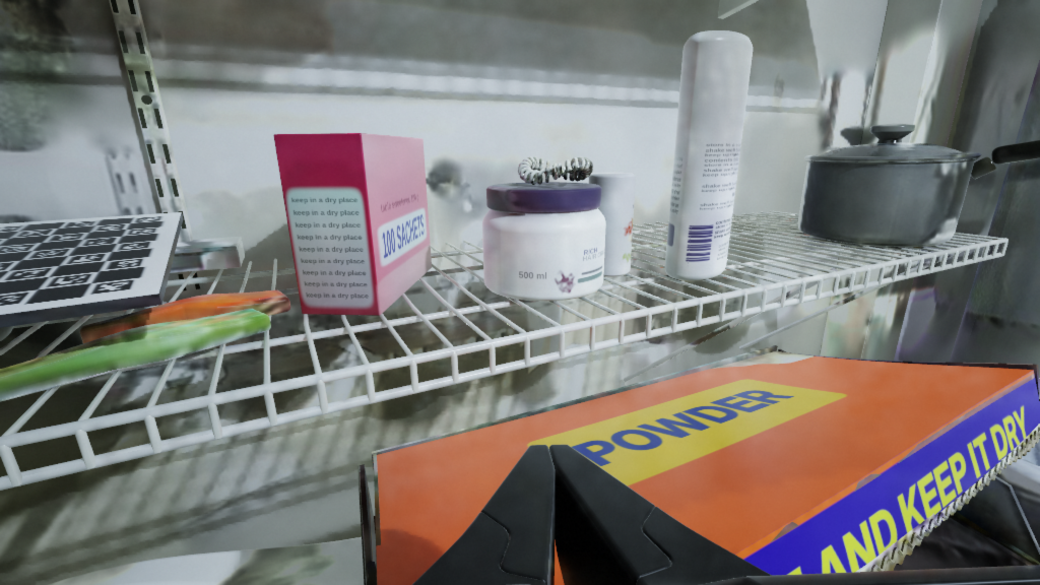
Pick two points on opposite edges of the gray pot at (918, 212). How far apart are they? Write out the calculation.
Actual size: about 10.1 cm
Edges: (917, 161), (924, 246)
Size in pixels = sqrt((924 - 917)^2 + (246 - 161)^2) = 85 px
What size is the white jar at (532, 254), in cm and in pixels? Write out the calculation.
Actual size: about 9.9 cm
Edges: (483, 255), (604, 254)
Size in pixels = sqrt((604 - 483)^2 + (255 - 254)^2) = 121 px
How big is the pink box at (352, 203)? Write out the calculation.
Actual size: about 12.6 cm
Edges: (348, 133), (360, 314)
Size in pixels = sqrt((360 - 348)^2 + (314 - 133)^2) = 181 px
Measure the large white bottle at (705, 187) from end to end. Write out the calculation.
Actual size: about 20.0 cm
Edges: (698, 280), (719, 30)
Size in pixels = sqrt((719 - 698)^2 + (280 - 30)^2) = 251 px
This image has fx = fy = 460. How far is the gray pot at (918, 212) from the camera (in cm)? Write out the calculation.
Distance from the camera = focal length * actual size / size in pixels = 460 * 10.1 / 85 = 54.7 cm
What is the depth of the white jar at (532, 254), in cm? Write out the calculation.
Distance from the camera = focal length * actual size / size in pixels = 460 * 9.9 / 121 = 37.6 cm
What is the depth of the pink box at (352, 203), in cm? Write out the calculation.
Distance from the camera = focal length * actual size / size in pixels = 460 * 12.6 / 181 = 32.0 cm
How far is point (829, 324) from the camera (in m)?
1.071
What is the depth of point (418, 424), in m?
0.671
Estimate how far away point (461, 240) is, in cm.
62.7
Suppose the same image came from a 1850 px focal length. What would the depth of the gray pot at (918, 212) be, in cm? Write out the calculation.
Distance from the camera = focal length * actual size / size in pixels = 1850 * 10.1 / 85 = 219.8 cm
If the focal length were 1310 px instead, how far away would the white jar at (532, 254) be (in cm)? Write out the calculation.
Distance from the camera = focal length * actual size / size in pixels = 1310 * 9.9 / 121 = 107.2 cm
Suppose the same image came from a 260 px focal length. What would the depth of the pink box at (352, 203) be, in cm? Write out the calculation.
Distance from the camera = focal length * actual size / size in pixels = 260 * 12.6 / 181 = 18.1 cm
